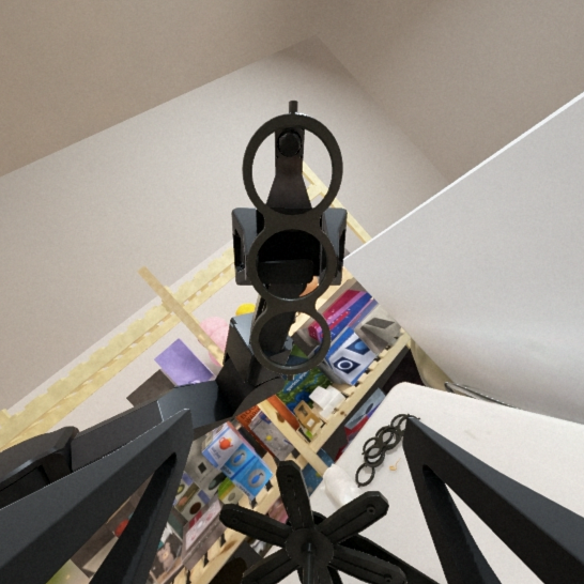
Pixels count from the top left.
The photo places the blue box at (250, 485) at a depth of 103 cm.
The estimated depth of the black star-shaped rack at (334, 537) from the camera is 34 cm.
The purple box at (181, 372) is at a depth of 102 cm.
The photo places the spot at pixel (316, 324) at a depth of 124 cm.
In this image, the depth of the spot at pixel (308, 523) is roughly 34 cm.
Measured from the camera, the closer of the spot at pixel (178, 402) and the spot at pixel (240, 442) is the spot at pixel (178, 402).
